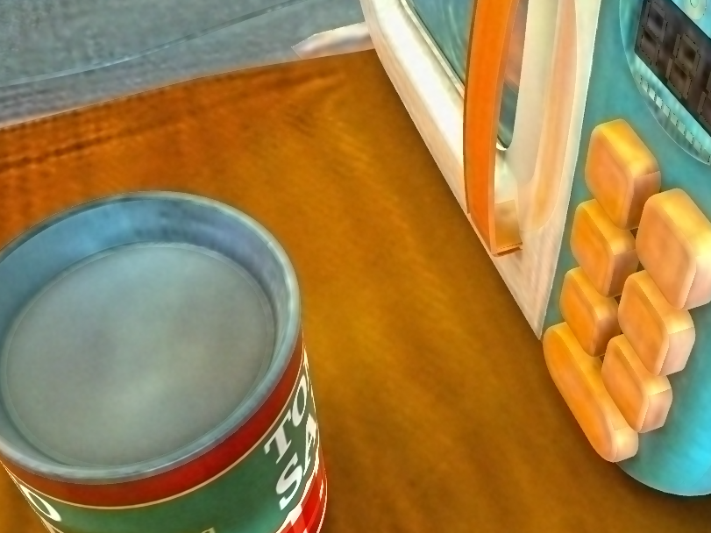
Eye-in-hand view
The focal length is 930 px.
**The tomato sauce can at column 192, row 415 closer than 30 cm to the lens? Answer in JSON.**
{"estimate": true}

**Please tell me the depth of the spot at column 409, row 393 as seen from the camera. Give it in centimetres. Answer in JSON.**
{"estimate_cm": 26.1}

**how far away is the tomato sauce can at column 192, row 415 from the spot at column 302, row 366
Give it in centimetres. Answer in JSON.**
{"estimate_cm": 2.4}

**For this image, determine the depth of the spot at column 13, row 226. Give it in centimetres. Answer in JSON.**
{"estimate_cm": 30.8}

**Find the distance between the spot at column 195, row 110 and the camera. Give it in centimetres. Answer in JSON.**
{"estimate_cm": 34.0}

